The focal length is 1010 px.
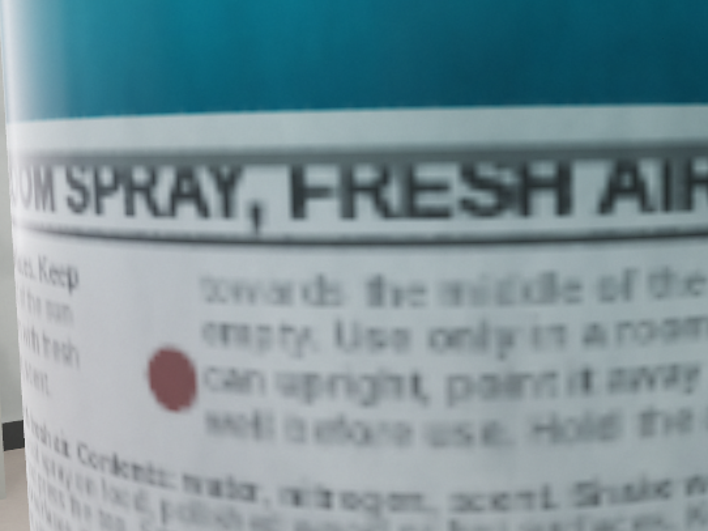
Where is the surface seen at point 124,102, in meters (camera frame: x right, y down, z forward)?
(-0.011, -0.008, 0.052)

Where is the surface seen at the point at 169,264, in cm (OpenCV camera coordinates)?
(-0.9, 0.0, 5.1)

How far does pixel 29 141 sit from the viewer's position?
59 millimetres

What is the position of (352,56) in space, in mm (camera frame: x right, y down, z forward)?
(0, -9, 46)

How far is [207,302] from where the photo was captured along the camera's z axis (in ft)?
0.164

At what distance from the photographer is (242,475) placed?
0.050 metres

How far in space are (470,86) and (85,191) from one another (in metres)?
0.022

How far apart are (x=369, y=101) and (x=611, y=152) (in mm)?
11

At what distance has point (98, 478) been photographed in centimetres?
5.7

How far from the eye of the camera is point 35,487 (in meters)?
0.065

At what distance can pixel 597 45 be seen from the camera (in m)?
0.044

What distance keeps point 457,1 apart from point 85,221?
0.023m

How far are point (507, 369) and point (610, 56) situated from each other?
0.015m

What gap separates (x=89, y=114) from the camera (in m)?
0.054

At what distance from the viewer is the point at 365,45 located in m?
0.045

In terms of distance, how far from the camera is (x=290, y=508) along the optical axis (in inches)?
1.95
